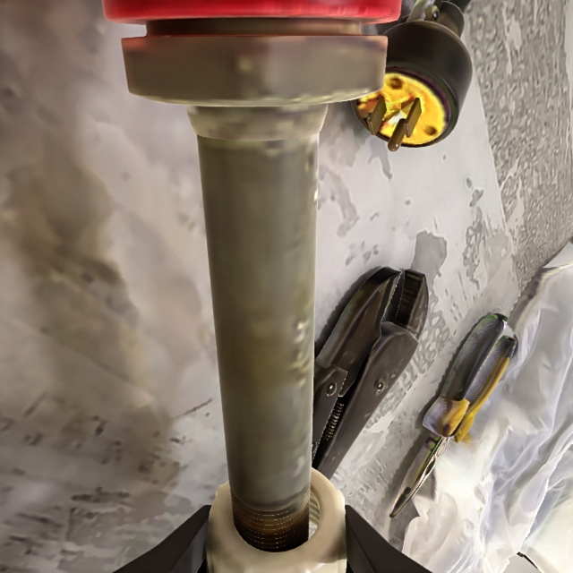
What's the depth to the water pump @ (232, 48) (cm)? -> 5.7 cm.
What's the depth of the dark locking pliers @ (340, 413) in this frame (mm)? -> 231 mm.
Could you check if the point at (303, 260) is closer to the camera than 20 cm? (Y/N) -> Y.
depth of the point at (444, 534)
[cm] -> 31.8 cm.
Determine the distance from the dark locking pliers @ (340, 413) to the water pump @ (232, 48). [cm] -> 19.9 cm.
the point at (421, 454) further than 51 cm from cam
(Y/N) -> N.
